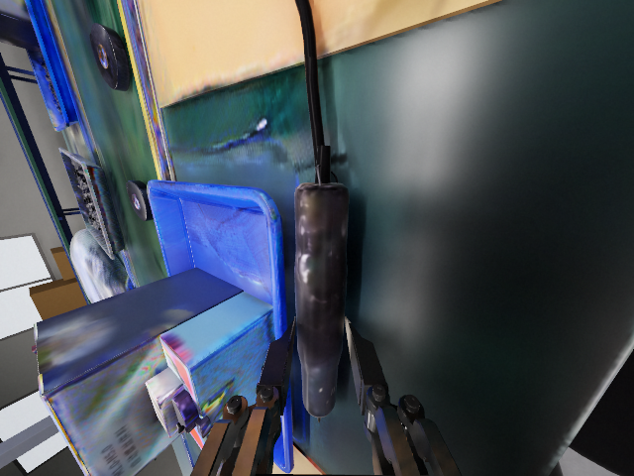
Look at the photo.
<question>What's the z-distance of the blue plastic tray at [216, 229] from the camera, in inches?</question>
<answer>9.9 in.</answer>
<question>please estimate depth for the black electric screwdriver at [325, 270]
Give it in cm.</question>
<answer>12.3 cm.</answer>
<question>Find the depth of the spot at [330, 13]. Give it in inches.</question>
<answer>4.5 in.</answer>
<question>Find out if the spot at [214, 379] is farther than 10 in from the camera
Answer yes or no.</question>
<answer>No.</answer>
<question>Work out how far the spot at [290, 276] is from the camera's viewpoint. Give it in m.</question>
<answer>0.196 m.</answer>
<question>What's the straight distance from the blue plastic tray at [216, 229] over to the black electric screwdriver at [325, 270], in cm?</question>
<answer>18.5 cm.</answer>
